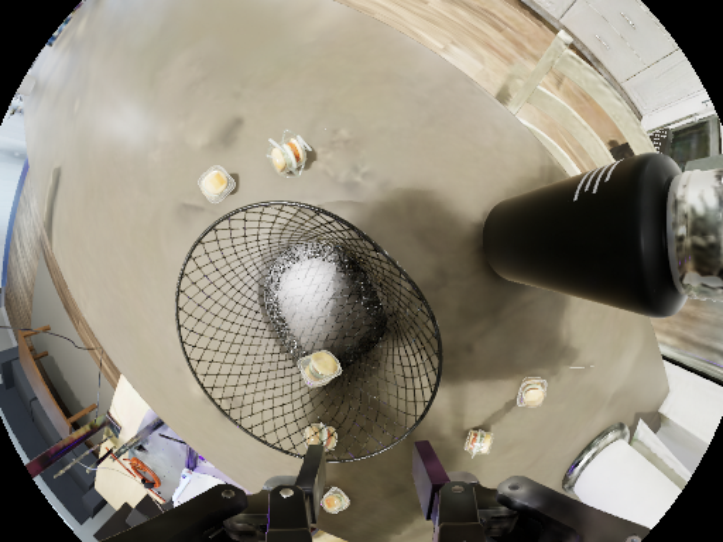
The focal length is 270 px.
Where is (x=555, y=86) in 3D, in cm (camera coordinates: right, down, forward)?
(118.7, -112.6, 105.5)

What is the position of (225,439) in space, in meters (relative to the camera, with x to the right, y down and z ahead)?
(-0.191, 0.236, 0.290)

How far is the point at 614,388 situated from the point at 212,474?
0.75 meters

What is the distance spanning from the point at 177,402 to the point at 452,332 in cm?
38.2

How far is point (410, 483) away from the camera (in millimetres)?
287

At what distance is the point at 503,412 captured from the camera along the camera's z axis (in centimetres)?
27.5

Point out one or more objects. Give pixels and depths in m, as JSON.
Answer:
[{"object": "clear plastic container", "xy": [319, 369], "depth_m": 0.234}, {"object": "wooden chair", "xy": [562, 55], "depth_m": 0.219}, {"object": "black basket", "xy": [343, 222], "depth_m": 0.155}, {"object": "orange cord", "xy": [136, 467], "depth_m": 0.389}, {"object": "black bottle", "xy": [548, 239], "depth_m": 0.142}]

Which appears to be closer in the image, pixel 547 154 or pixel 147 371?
pixel 547 154

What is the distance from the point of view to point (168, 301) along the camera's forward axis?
0.28 metres

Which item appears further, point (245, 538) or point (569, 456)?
point (569, 456)

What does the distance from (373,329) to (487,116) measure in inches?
10.66

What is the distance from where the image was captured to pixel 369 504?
11.54 inches

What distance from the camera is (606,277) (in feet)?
0.32

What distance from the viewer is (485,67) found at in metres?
1.07

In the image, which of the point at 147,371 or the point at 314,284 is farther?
the point at 147,371

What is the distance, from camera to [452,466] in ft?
0.93

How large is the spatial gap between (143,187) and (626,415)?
2.905 ft

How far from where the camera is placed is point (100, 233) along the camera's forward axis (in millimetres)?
272
